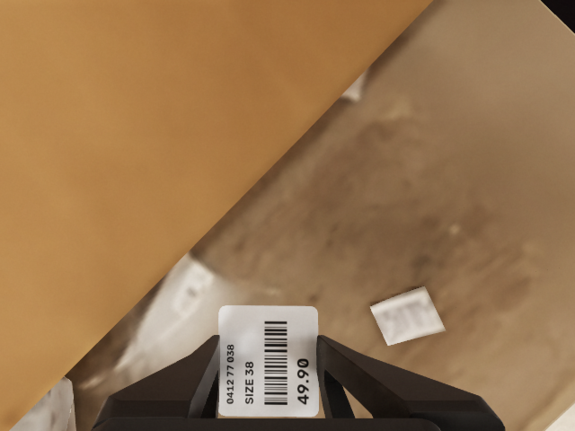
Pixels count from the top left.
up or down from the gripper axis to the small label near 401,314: down
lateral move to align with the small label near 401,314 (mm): right 100
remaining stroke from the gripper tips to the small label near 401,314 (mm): 106
